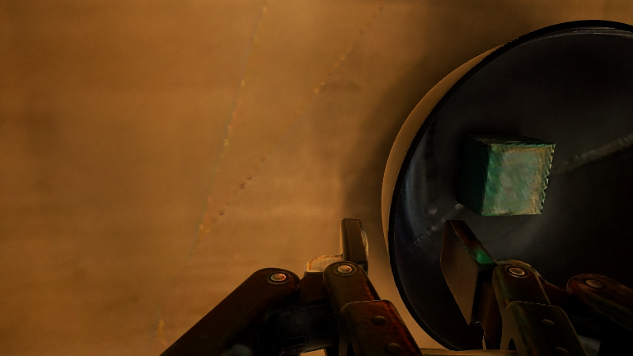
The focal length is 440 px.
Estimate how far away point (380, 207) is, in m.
0.258
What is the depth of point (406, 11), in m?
0.227
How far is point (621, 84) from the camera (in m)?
0.227
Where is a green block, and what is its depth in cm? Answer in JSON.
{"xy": [488, 160], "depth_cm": 22.6}
